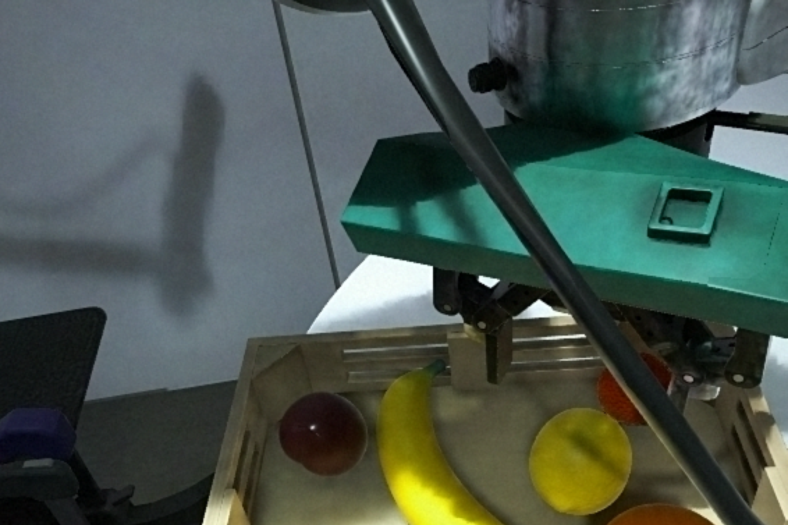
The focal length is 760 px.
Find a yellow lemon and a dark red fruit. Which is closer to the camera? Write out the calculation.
Yellow lemon: at (567, 450), depth ~ 40.1 cm
Dark red fruit: at (333, 440), depth ~ 44.4 cm
Depths: 40.1 < 44.4
Closer: yellow lemon
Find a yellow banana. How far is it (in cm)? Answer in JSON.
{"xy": [437, 489], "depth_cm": 41.3}
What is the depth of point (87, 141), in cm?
125.7
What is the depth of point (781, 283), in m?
0.19
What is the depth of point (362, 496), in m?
0.46
